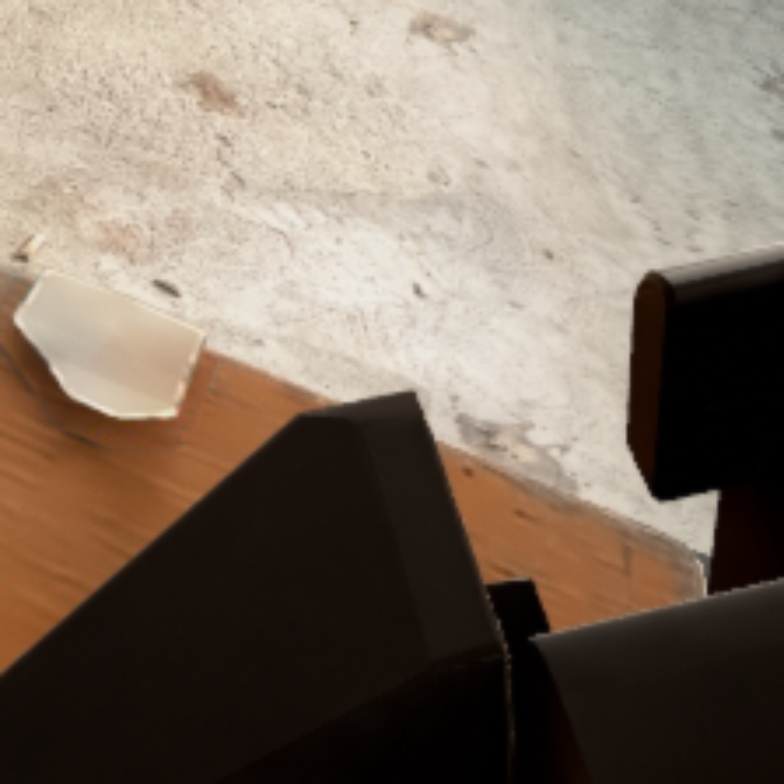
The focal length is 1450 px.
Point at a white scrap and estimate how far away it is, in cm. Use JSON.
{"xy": [96, 344], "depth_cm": 18.9}
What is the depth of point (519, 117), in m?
1.872
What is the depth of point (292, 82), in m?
1.751
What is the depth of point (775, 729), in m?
0.061
